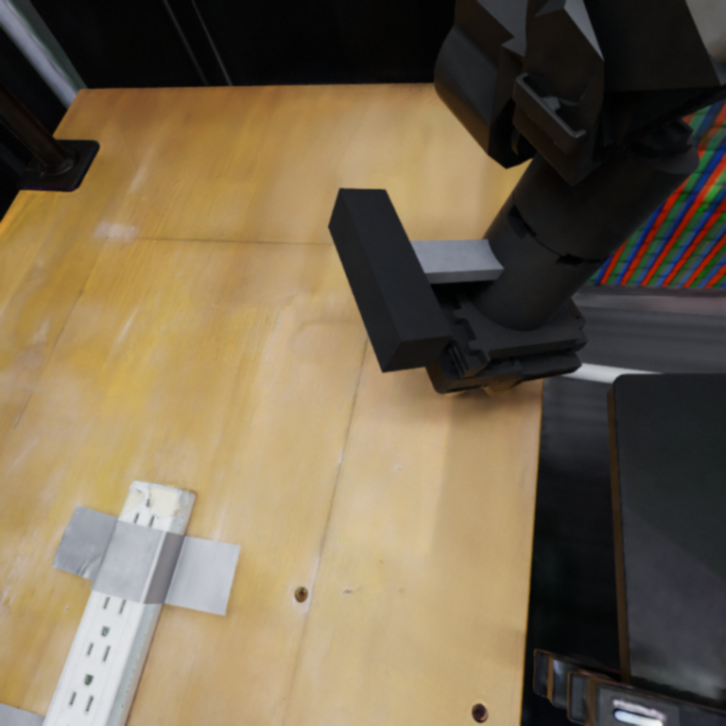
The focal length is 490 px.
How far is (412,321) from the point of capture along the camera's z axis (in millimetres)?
206

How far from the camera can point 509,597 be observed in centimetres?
32.2

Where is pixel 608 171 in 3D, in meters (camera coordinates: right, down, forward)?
(0.094, -0.073, 0.190)

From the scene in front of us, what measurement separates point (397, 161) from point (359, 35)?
0.558 ft

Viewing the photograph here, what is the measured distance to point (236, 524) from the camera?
1.226 ft

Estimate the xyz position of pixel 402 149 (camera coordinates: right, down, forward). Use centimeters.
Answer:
(4.0, -21.7, 50.3)

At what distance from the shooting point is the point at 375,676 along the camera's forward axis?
12.48 inches

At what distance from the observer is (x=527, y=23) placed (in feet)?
0.534

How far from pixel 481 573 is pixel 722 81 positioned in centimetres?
29.8

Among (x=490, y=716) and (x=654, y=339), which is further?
(x=654, y=339)

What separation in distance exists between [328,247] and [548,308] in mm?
262

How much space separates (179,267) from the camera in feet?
1.607

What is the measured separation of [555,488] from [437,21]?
0.883m

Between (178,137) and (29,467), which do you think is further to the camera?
(178,137)

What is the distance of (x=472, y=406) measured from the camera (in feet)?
1.243

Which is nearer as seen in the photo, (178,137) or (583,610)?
(178,137)

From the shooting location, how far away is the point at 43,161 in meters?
0.565
